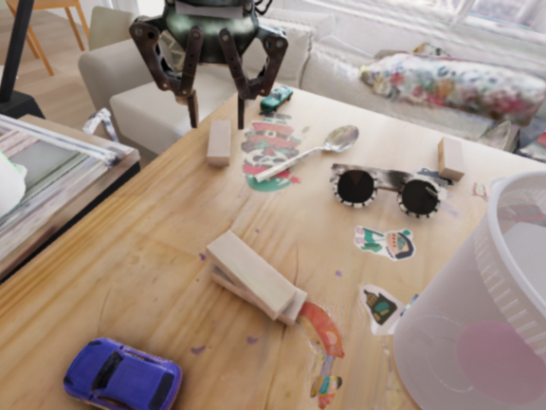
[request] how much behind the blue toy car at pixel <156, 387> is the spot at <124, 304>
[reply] About 5 cm.
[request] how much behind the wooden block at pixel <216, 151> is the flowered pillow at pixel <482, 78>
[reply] About 80 cm.
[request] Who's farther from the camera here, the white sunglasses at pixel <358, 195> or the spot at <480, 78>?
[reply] The spot at <480, 78>.
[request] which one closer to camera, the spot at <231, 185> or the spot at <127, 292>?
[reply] The spot at <127, 292>.
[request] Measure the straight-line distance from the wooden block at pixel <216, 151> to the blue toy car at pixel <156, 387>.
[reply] About 23 cm.
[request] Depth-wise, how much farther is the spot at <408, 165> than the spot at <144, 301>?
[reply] About 15 cm.
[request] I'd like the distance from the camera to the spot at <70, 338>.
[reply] About 20 cm.
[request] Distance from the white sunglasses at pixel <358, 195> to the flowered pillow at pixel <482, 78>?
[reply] About 122 cm.
